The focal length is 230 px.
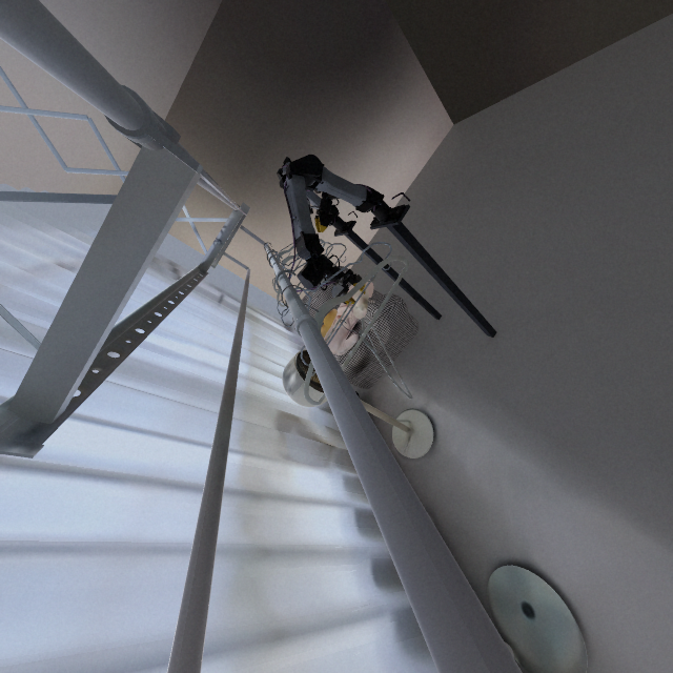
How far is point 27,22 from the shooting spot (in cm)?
9.1

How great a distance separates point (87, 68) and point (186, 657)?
14.80 inches

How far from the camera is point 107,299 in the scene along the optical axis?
261 mm

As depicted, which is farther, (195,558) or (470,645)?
(195,558)

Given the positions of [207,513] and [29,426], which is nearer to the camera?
[207,513]

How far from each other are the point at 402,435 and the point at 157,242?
1.705m

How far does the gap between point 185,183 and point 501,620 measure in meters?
1.684

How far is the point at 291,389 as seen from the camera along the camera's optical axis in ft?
3.284

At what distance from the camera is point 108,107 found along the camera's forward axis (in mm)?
148

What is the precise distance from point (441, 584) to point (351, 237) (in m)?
1.478

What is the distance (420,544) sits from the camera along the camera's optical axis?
0.292 ft

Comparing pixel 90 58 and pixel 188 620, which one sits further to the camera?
pixel 188 620

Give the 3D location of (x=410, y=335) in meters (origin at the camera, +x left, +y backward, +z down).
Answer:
(-0.614, -1.883, -0.004)

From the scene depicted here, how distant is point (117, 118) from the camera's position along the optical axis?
16.1cm

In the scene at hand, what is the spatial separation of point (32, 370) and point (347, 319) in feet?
5.156

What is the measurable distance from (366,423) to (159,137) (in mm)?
279

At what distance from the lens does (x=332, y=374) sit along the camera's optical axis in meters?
0.190

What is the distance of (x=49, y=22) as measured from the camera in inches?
3.89

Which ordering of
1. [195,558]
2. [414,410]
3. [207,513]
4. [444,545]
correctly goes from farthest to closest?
[414,410]
[207,513]
[195,558]
[444,545]

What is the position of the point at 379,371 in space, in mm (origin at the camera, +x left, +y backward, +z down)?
(-364, -1947, 301)

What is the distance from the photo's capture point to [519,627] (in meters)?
0.874

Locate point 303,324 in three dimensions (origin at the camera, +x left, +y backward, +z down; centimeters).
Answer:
(4.2, -29.0, -1.5)

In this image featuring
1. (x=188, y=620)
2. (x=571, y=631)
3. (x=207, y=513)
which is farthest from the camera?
(x=571, y=631)
